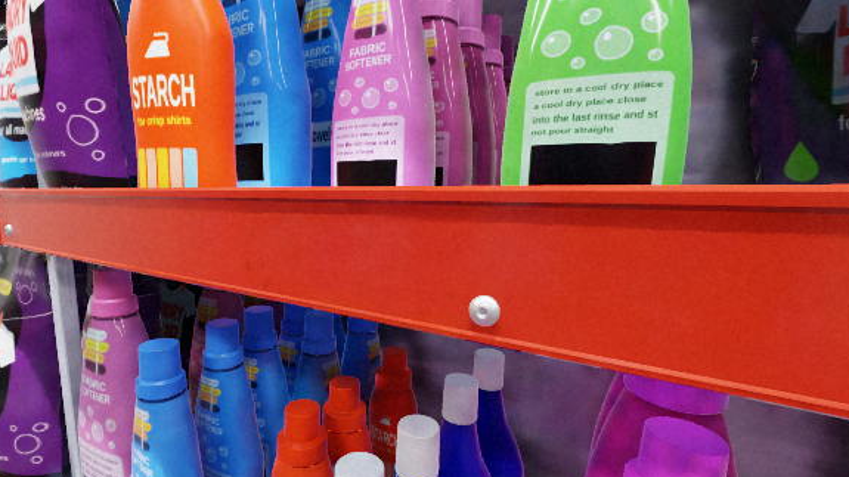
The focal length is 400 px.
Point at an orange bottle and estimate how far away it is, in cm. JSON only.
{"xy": [176, 148], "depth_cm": 21.4}
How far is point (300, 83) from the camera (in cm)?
26.5
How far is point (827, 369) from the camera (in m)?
0.086
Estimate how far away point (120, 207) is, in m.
0.236
